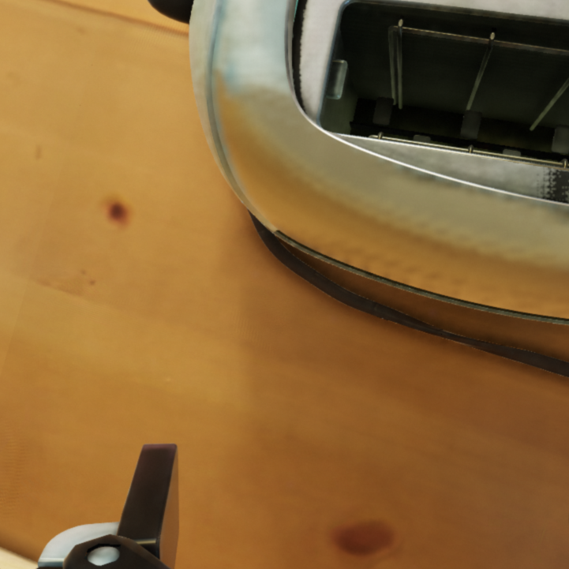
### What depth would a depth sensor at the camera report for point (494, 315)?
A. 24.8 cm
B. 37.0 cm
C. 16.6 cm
B

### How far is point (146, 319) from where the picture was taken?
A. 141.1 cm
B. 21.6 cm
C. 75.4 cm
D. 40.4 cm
D

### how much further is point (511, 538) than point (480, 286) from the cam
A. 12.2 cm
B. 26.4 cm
A

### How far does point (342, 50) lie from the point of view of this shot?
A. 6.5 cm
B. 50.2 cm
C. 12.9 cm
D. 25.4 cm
D

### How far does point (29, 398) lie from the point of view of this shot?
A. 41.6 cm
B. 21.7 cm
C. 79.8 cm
A

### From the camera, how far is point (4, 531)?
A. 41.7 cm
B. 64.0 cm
A

